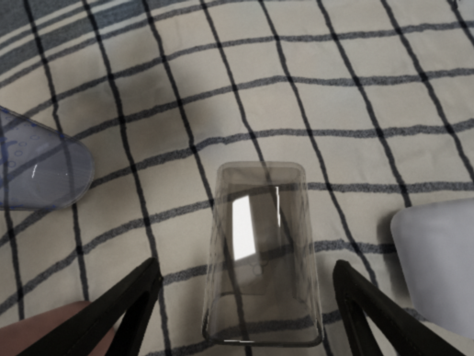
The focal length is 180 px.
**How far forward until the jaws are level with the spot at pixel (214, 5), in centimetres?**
Around 20.8 centimetres to go.

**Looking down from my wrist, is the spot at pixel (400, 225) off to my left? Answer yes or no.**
no

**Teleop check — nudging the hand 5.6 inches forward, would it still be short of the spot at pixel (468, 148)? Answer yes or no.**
no

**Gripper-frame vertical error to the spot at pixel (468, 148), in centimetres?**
Move the gripper 3.4 centimetres up.

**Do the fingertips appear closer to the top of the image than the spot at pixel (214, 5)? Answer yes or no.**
No.

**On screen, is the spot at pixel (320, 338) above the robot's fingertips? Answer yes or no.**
No.

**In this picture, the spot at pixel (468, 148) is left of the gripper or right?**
Right, no doubt.

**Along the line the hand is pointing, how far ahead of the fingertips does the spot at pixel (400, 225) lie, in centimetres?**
Approximately 3.1 centimetres.

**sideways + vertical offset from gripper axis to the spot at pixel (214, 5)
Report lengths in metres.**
The gripper should go 0.038 metres to the left and 0.156 metres up.

